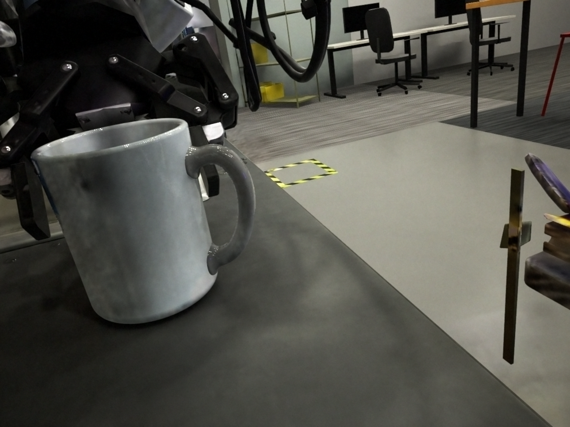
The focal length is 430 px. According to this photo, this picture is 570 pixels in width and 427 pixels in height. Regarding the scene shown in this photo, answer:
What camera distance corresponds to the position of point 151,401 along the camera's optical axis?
16.9 centimetres

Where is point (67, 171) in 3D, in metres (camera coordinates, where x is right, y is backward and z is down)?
(-0.092, -0.181, -0.018)

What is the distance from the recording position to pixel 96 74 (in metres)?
0.249

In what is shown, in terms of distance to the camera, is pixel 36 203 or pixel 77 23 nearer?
pixel 36 203

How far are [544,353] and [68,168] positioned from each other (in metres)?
1.472

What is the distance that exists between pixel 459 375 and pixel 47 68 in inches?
10.28

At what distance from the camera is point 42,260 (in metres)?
0.311

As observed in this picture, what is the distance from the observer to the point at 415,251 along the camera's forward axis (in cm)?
195.2

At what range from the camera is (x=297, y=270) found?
0.804 ft

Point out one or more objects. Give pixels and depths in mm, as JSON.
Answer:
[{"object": "cup", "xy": [148, 176], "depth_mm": 190}]

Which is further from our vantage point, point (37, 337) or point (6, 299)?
point (6, 299)

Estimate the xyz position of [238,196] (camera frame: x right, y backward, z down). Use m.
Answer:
(-0.024, -0.218, -0.008)

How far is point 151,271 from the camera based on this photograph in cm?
20.4

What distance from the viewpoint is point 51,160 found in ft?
0.595

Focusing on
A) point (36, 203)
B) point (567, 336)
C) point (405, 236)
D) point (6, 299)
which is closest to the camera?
point (36, 203)

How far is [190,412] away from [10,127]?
32.67 inches

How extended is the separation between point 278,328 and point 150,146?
0.100 metres

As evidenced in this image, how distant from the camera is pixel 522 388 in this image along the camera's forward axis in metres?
1.184
